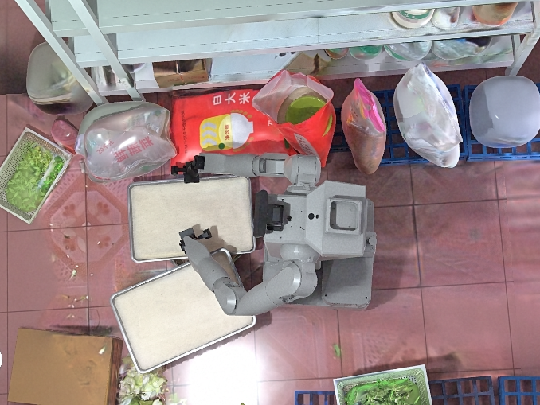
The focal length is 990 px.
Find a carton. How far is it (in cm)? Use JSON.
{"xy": [57, 375], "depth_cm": 451.9}
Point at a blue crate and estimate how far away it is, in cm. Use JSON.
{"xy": [490, 392], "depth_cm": 451.6}
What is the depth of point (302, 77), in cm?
441.5
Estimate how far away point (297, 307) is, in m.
4.675
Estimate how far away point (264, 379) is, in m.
4.699
